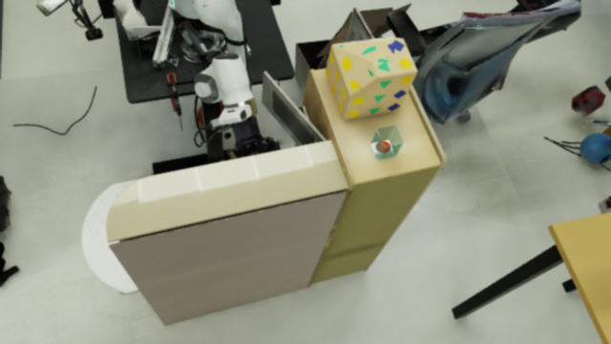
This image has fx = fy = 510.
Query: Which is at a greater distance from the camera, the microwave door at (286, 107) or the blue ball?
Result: the blue ball
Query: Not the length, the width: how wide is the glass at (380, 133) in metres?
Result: roughly 0.09 meters
